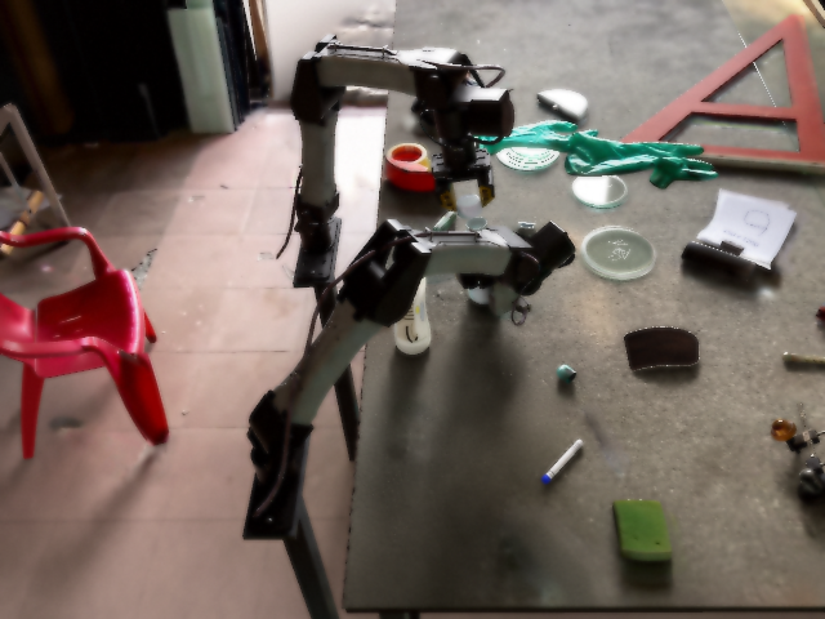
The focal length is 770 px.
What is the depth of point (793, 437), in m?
1.194
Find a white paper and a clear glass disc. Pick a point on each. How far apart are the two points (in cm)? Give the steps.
White paper: at (763, 239), depth ≈ 156.4 cm
Clear glass disc: at (597, 186), depth ≈ 171.5 cm
Offset across the image ≈ 33.1 cm
Depth offset = 171.5 - 156.4 = 15.1 cm
Total distance = √(offset across the image² + depth offset²) = √(33.1² + 15.1²) = 36.4 cm
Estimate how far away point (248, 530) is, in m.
1.165
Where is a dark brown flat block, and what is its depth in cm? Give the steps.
Position in the image: (647, 342)
Edge pixels: (625, 350), (699, 343)
Span in the image = √((699 - 625)² + (350 - 343)²) = 74 px
Physical span ≈ 13.4 cm
Distance = focal length · physical span / span in the image = 770 · 13.4 / 74 = 139.4 cm
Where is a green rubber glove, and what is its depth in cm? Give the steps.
Position in the image: (620, 155)
Edge pixels: (567, 155), (712, 170)
Span in the image = √((712 - 567)² + (170 - 155)²) = 146 px
Physical span ≈ 32.4 cm
Distance = focal length · physical span / span in the image = 770 · 32.4 / 146 = 170.9 cm
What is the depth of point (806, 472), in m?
1.128
